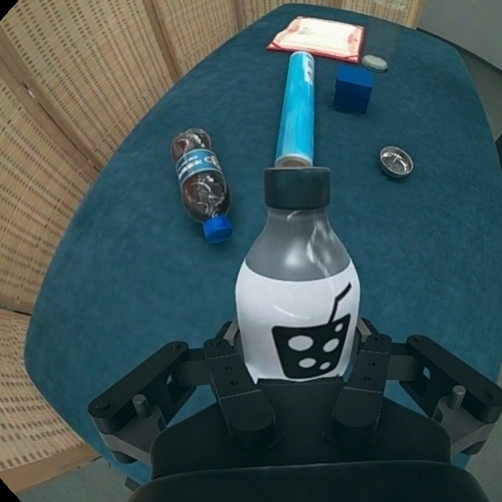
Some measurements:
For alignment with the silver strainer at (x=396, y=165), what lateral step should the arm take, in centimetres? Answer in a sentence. Measured sideways from the fingers, the position of the silver strainer at (x=396, y=165) is 15.5 cm right.
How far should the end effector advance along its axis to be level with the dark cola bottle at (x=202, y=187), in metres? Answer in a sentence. The approach depth from the fingertips to the dark cola bottle at (x=202, y=187) is about 0.110 m.
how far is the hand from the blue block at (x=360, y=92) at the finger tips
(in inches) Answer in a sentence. The blue block at (x=360, y=92) sits 14.5 in from the gripper's fingertips.
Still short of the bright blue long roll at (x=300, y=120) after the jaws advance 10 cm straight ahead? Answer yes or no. Yes.
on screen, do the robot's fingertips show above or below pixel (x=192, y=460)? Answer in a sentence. The robot's fingertips appear above pixel (x=192, y=460) in the image.
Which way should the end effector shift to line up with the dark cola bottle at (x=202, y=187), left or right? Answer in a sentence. Relative to the gripper, the dark cola bottle at (x=202, y=187) is on the left.
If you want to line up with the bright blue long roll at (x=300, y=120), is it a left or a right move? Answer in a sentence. To bring the tool in line with the bright blue long roll at (x=300, y=120), nudge it right.
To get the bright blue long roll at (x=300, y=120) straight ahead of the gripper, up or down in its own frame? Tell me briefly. You'd move up.
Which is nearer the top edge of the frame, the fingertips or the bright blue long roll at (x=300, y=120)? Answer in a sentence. The bright blue long roll at (x=300, y=120) is closer to the top edge than the fingertips.
